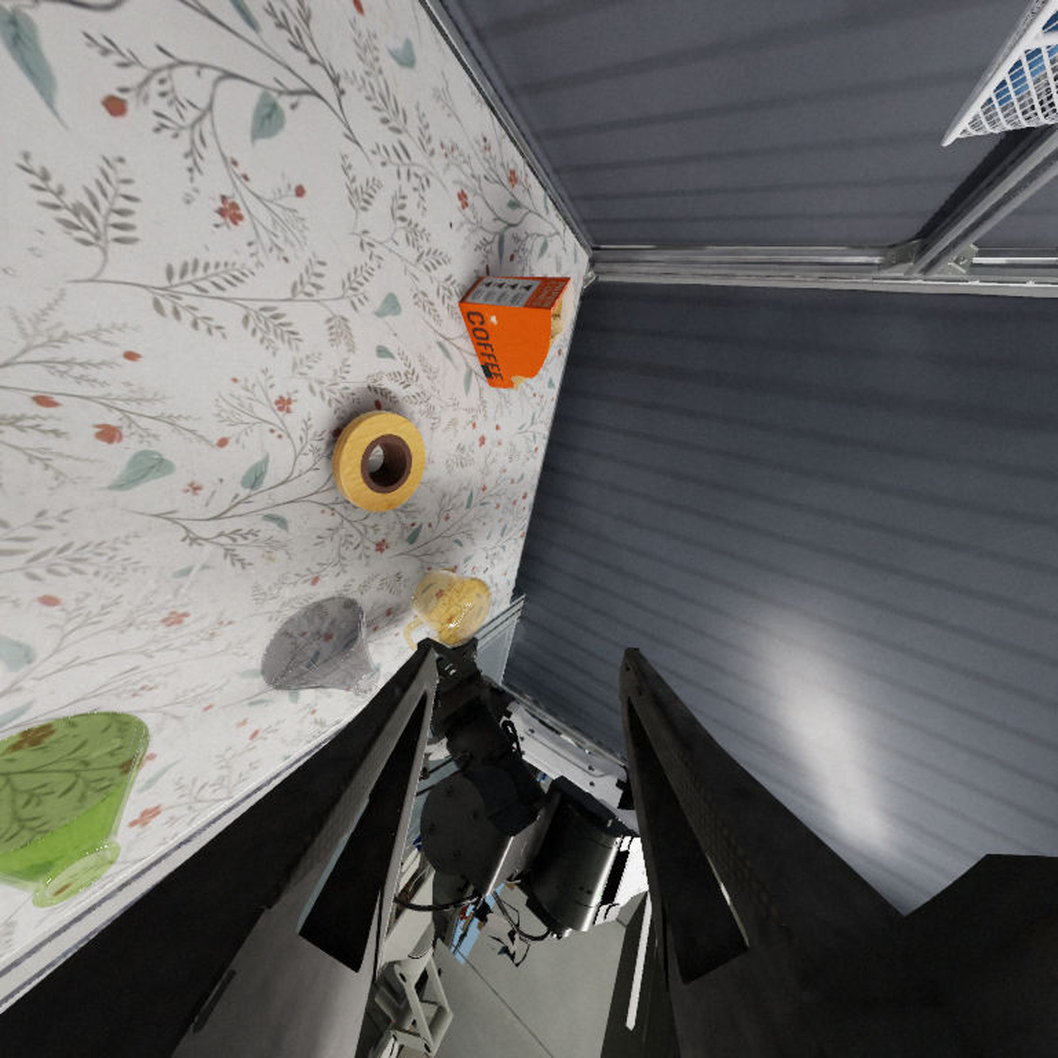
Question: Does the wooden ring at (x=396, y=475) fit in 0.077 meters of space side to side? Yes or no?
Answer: No.

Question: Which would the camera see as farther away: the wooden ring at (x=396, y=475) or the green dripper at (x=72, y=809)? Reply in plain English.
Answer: Between the wooden ring at (x=396, y=475) and the green dripper at (x=72, y=809), the one lying at greater depth is the wooden ring.

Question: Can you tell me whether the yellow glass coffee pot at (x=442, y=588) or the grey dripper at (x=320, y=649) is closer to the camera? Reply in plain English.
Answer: Weighing the yellow glass coffee pot at (x=442, y=588) against the grey dripper at (x=320, y=649) for camera distance, the nearer is the grey dripper.

